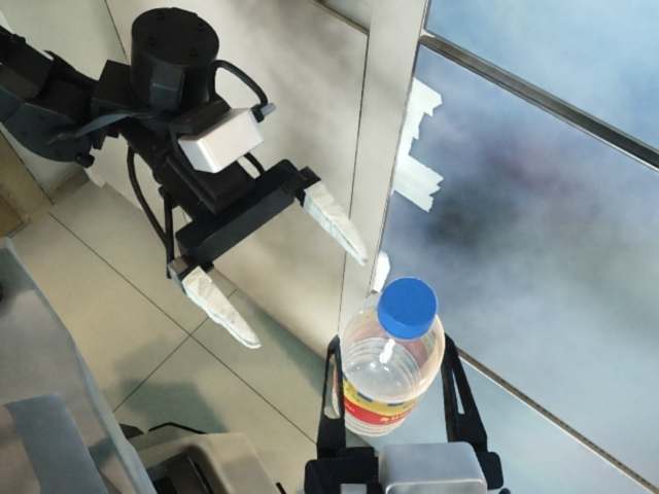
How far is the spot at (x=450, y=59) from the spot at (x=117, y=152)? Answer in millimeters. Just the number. 1122
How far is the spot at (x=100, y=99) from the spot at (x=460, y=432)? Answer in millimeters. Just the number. 324
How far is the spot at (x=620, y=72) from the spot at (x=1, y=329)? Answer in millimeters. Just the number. 742
